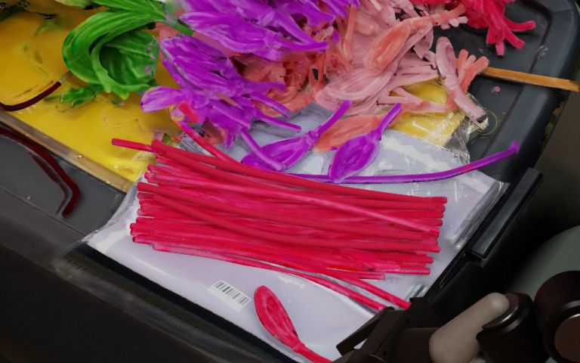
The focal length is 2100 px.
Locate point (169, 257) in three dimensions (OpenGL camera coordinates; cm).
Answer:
(-11.3, -7.2, -198.1)

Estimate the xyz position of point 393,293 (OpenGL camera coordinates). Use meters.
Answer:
(0.097, -0.104, -1.957)

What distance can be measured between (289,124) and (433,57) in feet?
0.575

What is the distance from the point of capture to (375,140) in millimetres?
2053

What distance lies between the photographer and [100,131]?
2086 mm

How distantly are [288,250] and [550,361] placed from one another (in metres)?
0.286

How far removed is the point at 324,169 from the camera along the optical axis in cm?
204.3

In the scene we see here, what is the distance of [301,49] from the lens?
200.6 cm

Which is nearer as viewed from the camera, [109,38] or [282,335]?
[282,335]

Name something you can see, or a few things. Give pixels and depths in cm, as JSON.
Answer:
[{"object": "salmon flower", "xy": [399, 31], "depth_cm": 206.8}, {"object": "pink pipe cleaner petal", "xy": [275, 318], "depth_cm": 192.2}, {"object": "loose purple petal", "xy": [350, 164], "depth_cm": 203.7}, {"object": "green pipe cleaner leaves", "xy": [107, 55], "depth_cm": 208.8}]

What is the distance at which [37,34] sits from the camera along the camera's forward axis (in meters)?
2.162

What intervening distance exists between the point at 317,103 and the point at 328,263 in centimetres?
17.8

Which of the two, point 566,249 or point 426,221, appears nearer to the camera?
point 426,221

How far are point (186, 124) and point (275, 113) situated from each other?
9.6 cm

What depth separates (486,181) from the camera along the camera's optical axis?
2027mm

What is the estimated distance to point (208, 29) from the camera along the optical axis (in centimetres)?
200.2

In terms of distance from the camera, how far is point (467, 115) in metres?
2.082

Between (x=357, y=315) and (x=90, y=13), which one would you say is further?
(x=90, y=13)
